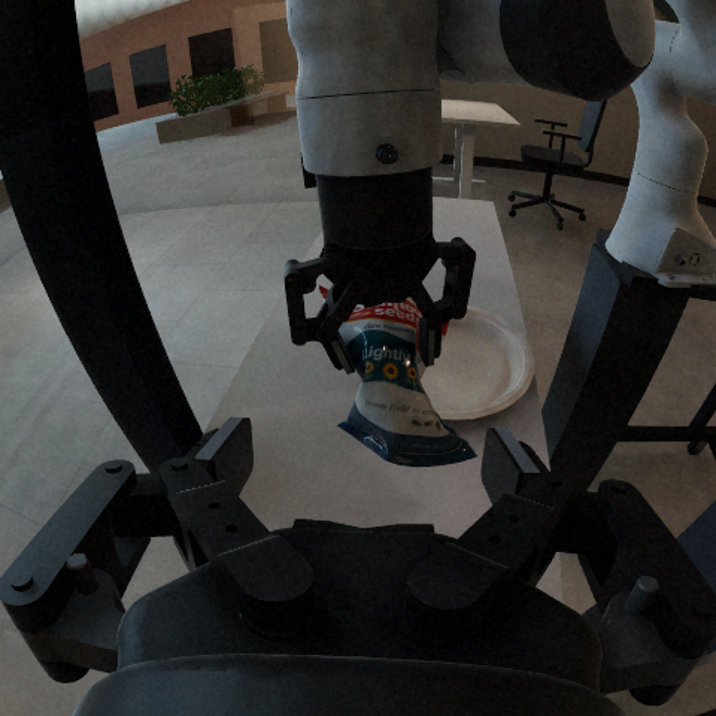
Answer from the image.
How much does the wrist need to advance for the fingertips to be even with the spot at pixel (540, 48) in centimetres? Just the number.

4.0

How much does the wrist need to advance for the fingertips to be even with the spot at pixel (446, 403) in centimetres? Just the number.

31.2

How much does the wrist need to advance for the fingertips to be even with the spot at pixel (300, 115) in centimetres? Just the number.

9.5

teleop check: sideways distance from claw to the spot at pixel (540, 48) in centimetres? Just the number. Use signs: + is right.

+8.2

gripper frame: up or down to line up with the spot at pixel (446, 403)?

down

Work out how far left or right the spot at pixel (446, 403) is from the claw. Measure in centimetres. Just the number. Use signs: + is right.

+8.4

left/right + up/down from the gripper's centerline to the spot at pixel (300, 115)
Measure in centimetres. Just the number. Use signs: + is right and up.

[-4.1, +15.3]

